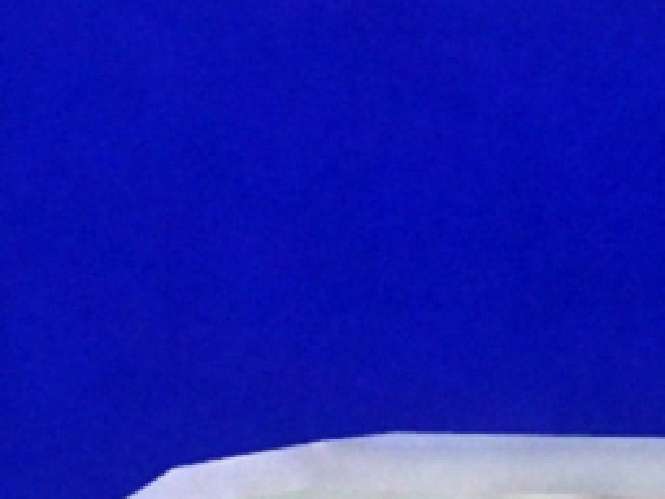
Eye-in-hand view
For this image, determine the depth of the spot at (120, 248). Answer in cm. No need to be exact. Just the number. 19
From the camera's point of view, is the spot at (66, 19) more than 9cm away? Yes or no? yes
Could you estimate how much farther the spot at (463, 380) is from the camera than the spot at (471, 448) (cm)? No need to be exact. Just the number. 10
The spot at (279, 482) and the spot at (53, 201): how much farther off is the second one (cm)? No need to be exact. Just the number. 11
How far away from the viewer does the spot at (9, 328) sit (cm)? No need to be exact. Just the number. 19
Give me the direct distance from the spot at (9, 328) to the spot at (279, 482). Answer in cm. No need to be exact. Just the number. 11
What's the length of the vector from the spot at (463, 380) to the spot at (53, 201) (cm)? No need to be exact. Just the number. 4
Estimate the true distance between the spot at (120, 248) and the spot at (66, 19). Answer in cm. No need to be exact. Just the number. 2
